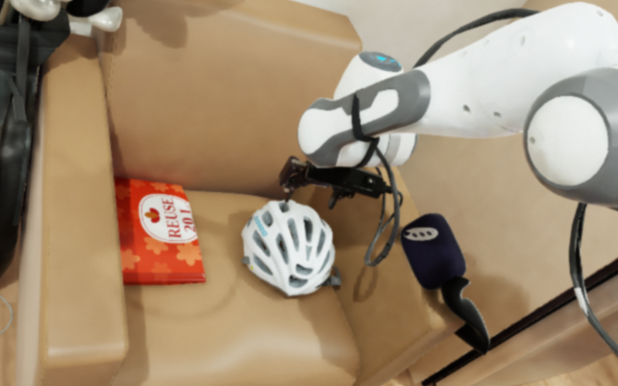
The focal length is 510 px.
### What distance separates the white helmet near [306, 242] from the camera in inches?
42.3 in

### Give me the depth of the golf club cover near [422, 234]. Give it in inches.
39.7 in

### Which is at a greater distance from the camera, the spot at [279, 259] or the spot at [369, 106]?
the spot at [279, 259]

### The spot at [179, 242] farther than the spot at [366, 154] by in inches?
12.9 in

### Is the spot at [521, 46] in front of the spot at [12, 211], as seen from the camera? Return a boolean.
true

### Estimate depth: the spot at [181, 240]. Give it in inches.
41.9 in

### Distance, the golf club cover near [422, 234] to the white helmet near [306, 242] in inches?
9.4 in

